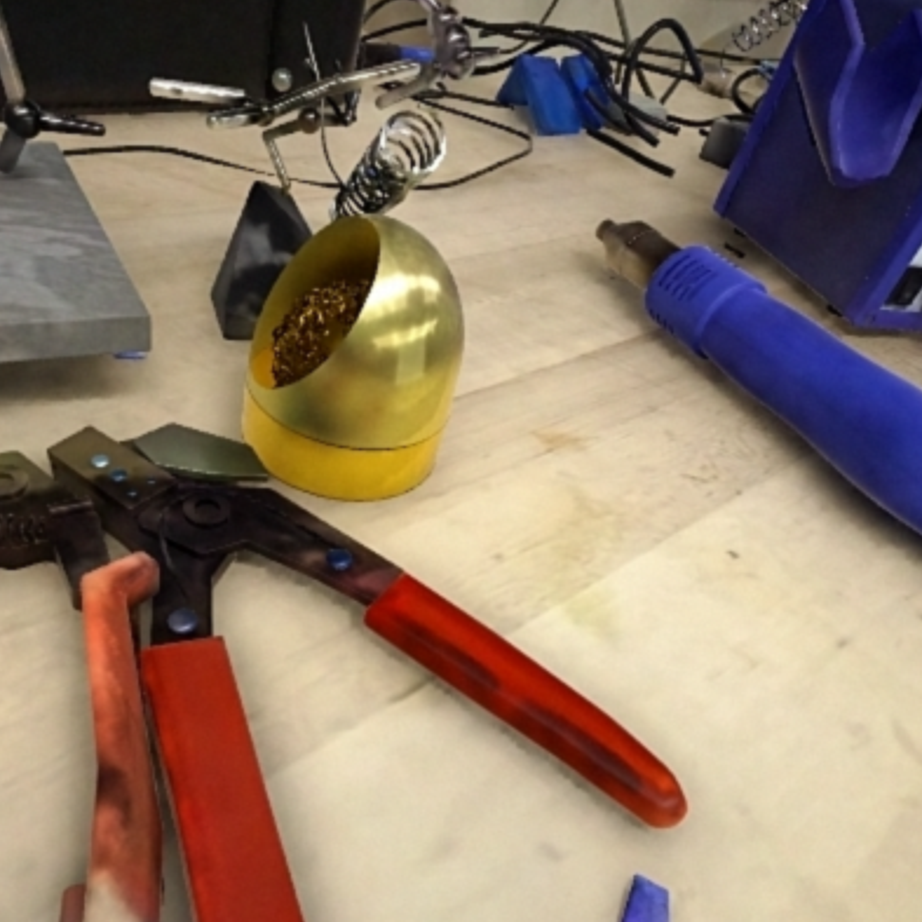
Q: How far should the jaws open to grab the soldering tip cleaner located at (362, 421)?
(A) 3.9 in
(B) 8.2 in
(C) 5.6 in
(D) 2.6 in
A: D
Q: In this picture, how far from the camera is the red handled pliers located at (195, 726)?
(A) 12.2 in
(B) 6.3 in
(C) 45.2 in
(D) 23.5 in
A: B
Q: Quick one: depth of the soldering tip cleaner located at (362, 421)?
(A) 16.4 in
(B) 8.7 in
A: B
